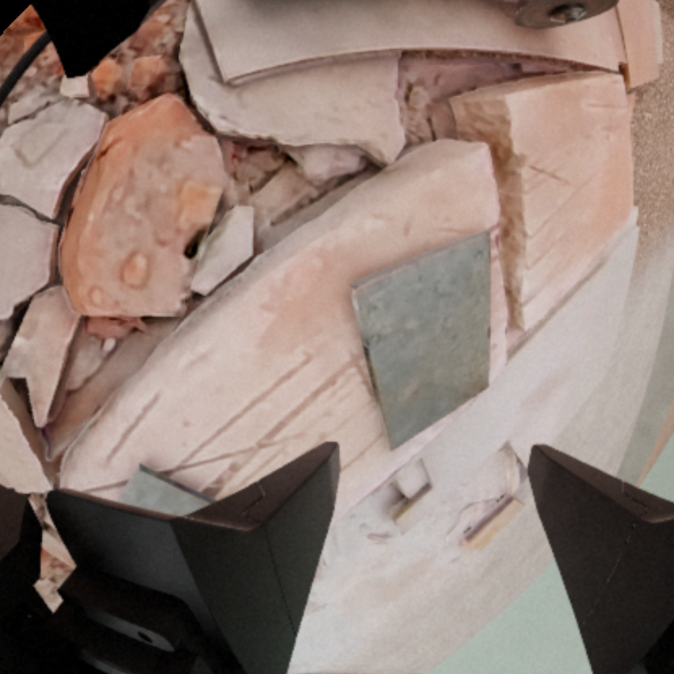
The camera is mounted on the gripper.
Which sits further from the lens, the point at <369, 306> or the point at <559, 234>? The point at <559, 234>, by depth.
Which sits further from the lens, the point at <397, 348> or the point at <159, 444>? The point at <397, 348>, by depth.
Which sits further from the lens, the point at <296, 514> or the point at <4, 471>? The point at <4, 471>, by depth.
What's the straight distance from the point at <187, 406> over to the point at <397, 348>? 4.9 inches or so.
